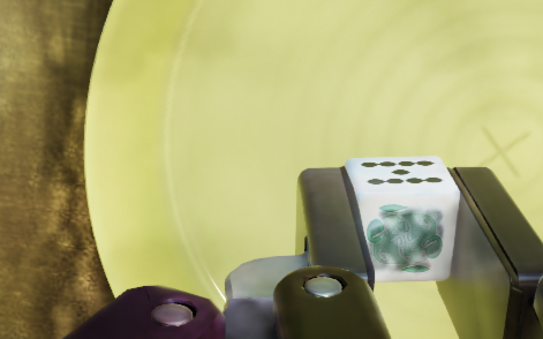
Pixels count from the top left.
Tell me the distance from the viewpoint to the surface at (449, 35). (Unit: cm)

Approximately 23.2 cm.

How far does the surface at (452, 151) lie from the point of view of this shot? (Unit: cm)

It's 24.2 cm away.

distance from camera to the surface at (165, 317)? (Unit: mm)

It's roughly 116 mm from the lens.

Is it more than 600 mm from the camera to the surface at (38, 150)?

No

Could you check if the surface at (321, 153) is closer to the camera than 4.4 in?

No

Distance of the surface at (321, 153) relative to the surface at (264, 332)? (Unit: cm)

That's roughly 12.0 cm.

